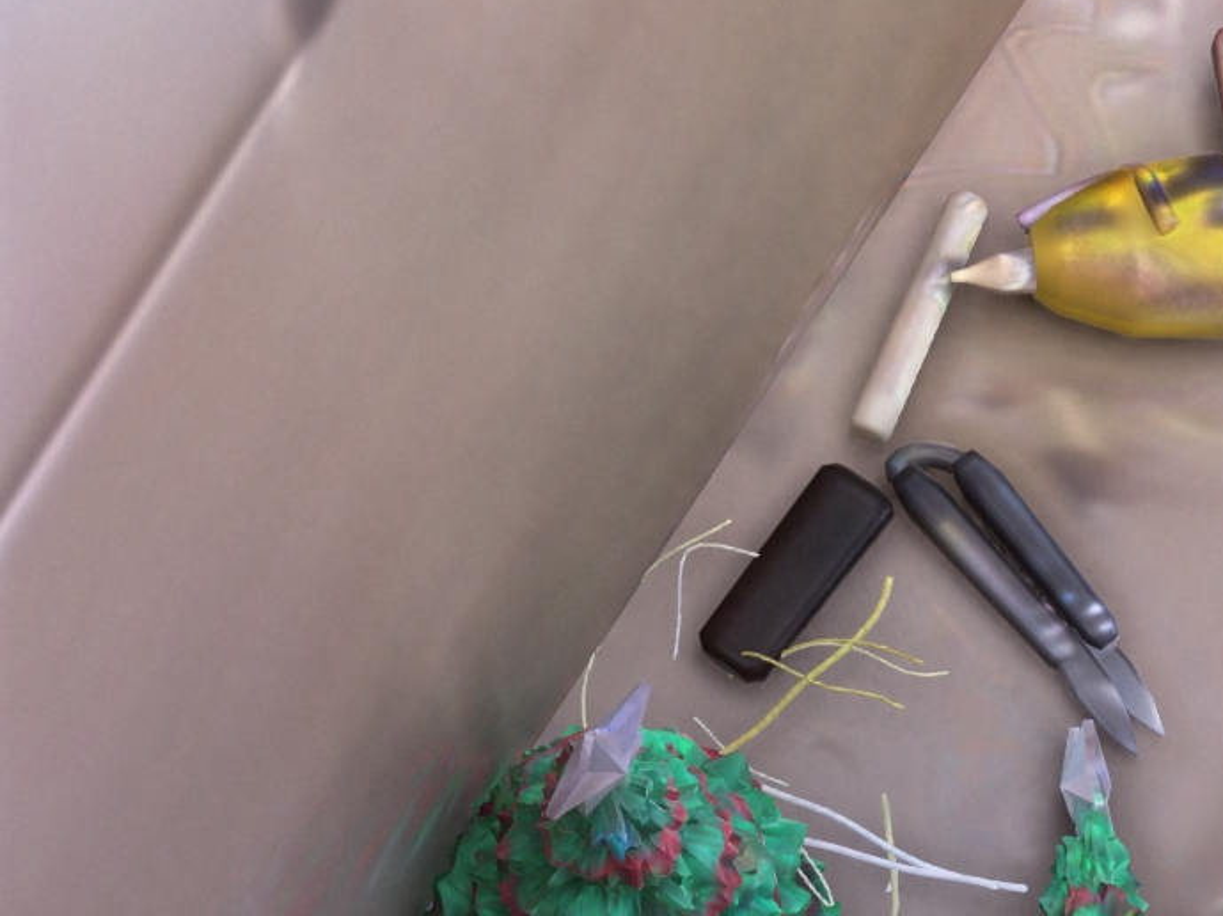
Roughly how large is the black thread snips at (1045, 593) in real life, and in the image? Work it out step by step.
Real size ~ 9.4 cm
Endpoints: (908, 443), (1158, 717)
Apparent size = sqrt((1158 - 908)**2 + (717 - 443)**2) = 371 px
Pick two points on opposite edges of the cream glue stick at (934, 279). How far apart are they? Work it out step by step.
Real size ~ 7.2 cm
Endpoints: (864, 440), (972, 193)
Apparent size = sqrt((972 - 864)**2 + (440 - 193)**2) = 270 px
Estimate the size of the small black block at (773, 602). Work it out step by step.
Real size ~ 6.1 cm
Endpoints: (723, 670), (866, 480)
Apparent size = sqrt((866 - 723)**2 + (670 - 480)**2) = 238 px
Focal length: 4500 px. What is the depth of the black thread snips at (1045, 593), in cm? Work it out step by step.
Depth = focal length * real size / apparent size = 4500 * 9.4 / 371 = 114.0 cm
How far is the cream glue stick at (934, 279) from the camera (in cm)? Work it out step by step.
Depth = focal length * real size / apparent size = 4500 * 7.2 / 270 = 120.0 cm
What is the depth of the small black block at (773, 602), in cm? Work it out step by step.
Depth = focal length * real size / apparent size = 4500 * 6.1 / 238 = 115.3 cm
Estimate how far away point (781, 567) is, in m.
1.134
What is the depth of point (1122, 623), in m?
1.136
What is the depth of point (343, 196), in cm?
77.0
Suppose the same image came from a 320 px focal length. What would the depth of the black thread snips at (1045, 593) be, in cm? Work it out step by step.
Depth = focal length * real size / apparent size = 320 * 9.4 / 371 = 8.1 cm
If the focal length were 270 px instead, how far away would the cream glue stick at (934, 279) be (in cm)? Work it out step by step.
Depth = focal length * real size / apparent size = 270 * 7.2 / 270 = 7.2 cm
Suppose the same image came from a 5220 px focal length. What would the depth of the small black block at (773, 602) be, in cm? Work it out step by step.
Depth = focal length * real size / apparent size = 5220 * 6.1 / 238 = 133.8 cm
